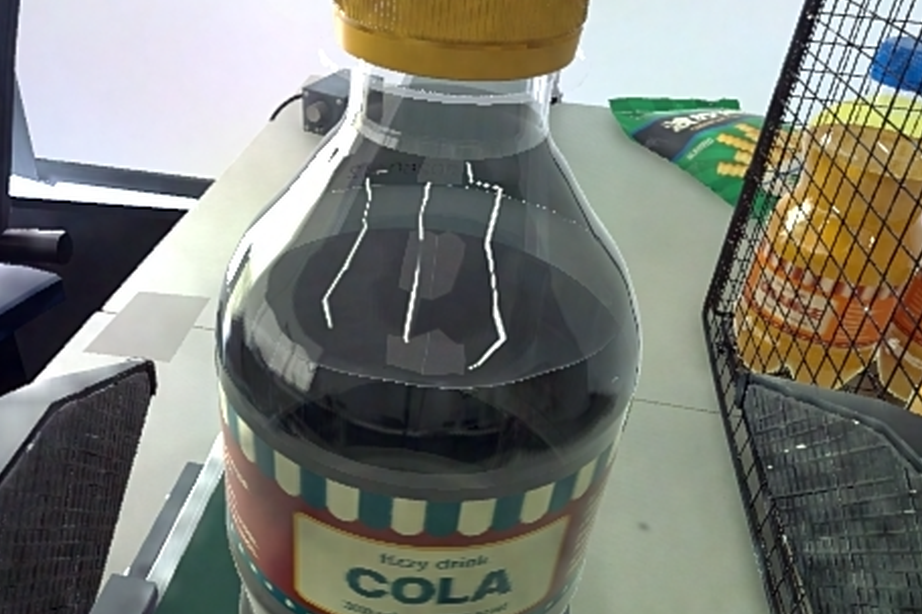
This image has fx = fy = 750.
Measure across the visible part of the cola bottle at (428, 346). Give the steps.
Actual size ~ 5.4 cm
Opposite edges: (214, 346), (642, 346)
Apparent size = 642 - 214 = 428 px
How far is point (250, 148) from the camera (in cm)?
57.4
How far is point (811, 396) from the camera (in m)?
0.089
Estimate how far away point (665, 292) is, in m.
0.427
